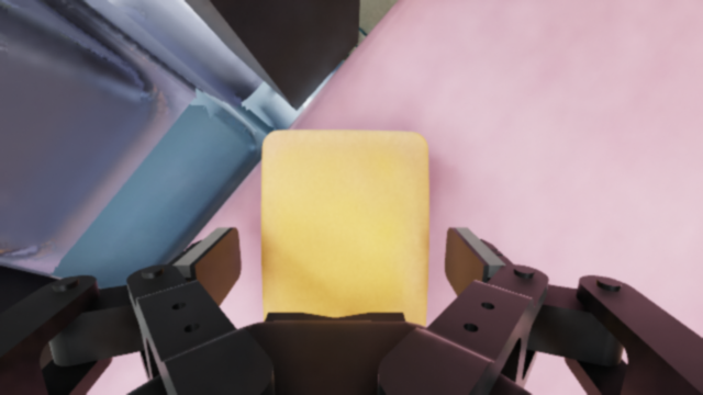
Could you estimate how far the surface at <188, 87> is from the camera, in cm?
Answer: 31.8 cm
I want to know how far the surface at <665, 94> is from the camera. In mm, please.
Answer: 167 mm
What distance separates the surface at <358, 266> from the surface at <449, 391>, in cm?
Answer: 9.8 cm
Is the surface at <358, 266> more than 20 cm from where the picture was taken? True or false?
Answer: false
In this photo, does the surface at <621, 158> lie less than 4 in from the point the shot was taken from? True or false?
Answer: false
